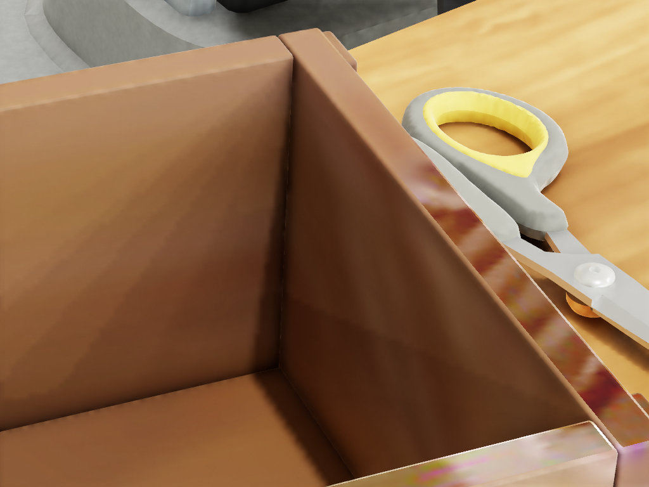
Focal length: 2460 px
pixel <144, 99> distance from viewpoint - 45.4 cm
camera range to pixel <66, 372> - 48.2 cm
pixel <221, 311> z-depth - 48.9 cm
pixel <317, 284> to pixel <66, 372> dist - 5.3 cm
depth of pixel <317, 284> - 47.5 cm
